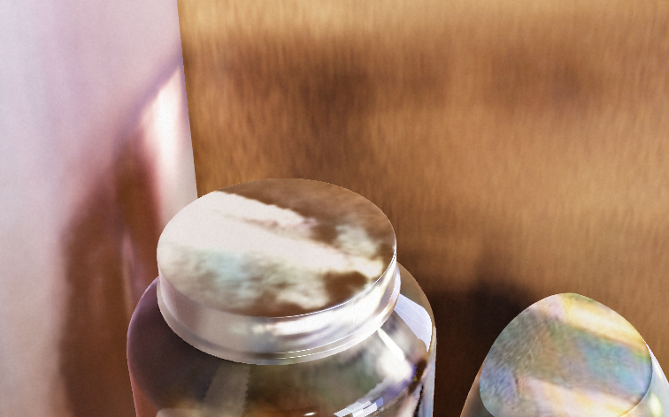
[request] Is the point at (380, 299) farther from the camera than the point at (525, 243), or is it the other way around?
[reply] the point at (525, 243)
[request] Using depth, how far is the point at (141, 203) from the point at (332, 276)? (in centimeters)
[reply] 10.4 cm
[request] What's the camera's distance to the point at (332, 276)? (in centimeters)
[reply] 24.8 cm
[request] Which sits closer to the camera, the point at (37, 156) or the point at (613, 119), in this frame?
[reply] the point at (37, 156)
